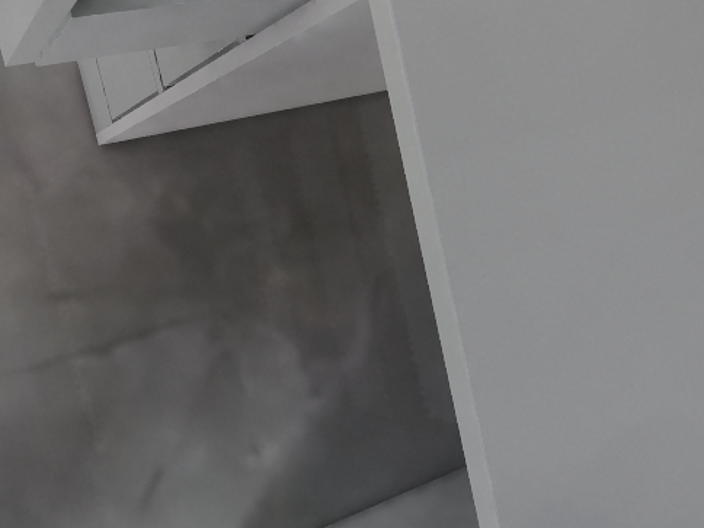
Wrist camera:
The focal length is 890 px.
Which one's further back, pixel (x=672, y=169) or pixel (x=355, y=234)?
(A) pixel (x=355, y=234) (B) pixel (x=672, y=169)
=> A
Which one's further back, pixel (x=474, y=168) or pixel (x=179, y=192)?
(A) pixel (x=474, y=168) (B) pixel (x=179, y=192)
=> B
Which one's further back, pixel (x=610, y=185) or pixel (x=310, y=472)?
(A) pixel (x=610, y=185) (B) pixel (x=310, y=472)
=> B
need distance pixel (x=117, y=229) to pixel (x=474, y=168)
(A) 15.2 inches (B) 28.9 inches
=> B
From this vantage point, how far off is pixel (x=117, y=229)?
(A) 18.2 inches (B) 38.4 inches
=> B
